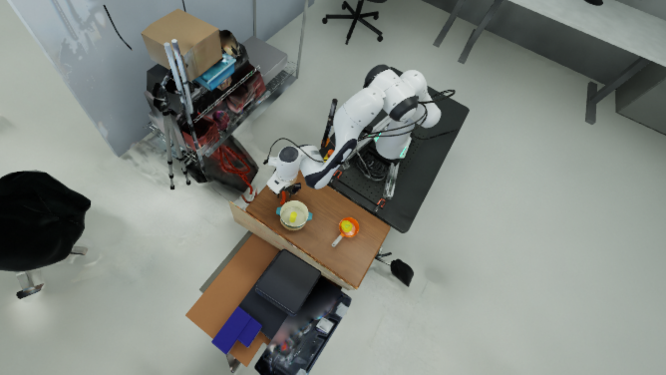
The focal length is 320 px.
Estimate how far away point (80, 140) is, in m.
2.126
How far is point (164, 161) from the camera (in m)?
2.132
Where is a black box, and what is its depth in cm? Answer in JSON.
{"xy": [292, 286], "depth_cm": 125.9}
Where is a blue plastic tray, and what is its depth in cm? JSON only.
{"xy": [216, 75], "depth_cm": 156.7}
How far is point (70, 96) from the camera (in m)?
2.305
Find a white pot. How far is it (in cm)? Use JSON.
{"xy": [301, 222], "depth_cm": 138.6}
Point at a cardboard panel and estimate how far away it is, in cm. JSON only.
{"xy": [245, 219], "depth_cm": 132.0}
